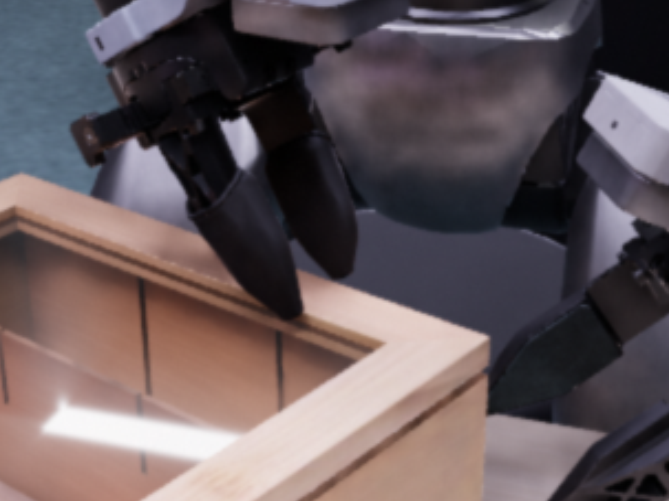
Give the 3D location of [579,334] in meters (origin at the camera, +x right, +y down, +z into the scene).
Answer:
(0.084, 0.029, 0.518)

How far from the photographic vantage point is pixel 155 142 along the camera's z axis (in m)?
0.491

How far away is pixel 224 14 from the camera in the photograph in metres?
0.473

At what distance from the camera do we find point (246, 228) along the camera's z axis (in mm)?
484

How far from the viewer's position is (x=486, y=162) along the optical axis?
27.57 inches

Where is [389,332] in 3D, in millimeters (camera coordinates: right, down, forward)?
(18, 26, 487)

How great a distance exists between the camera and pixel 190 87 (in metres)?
0.472

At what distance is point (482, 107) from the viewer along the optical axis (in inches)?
27.08

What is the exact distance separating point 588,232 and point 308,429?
0.279 m

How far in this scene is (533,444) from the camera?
1.926 ft

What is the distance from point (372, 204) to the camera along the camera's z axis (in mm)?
748

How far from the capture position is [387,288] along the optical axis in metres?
1.124

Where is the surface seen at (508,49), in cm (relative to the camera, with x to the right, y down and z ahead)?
(7.8, -9.0, 67.9)
